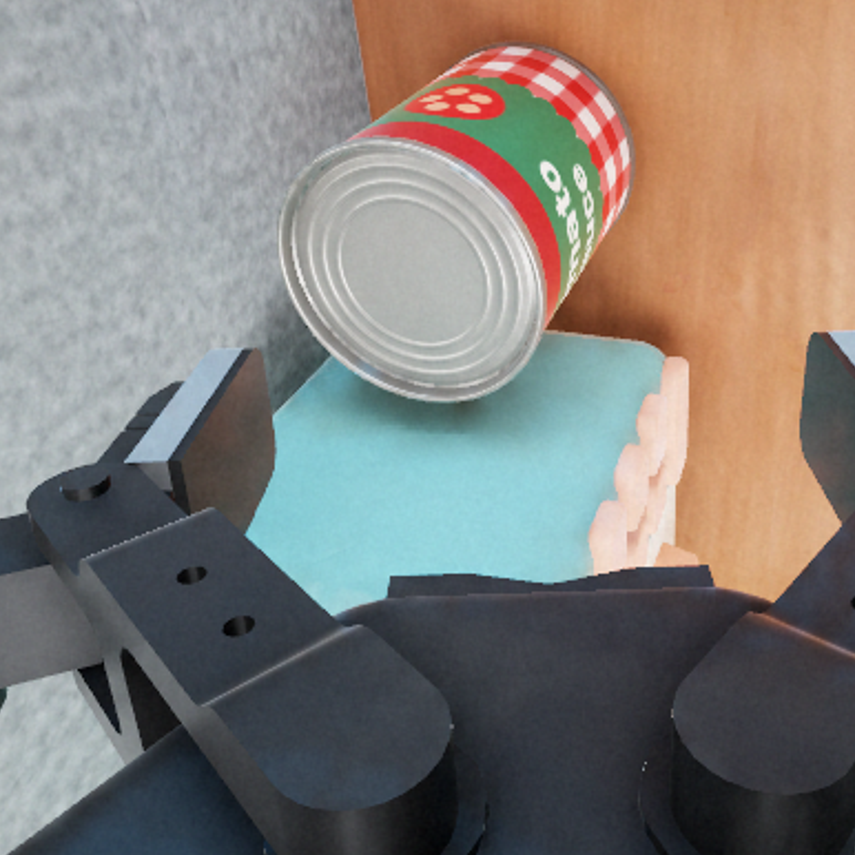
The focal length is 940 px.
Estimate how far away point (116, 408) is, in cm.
20.7
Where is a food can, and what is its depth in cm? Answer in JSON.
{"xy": [508, 204], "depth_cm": 19.6}
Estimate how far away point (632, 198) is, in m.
0.276
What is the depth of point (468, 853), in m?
0.061
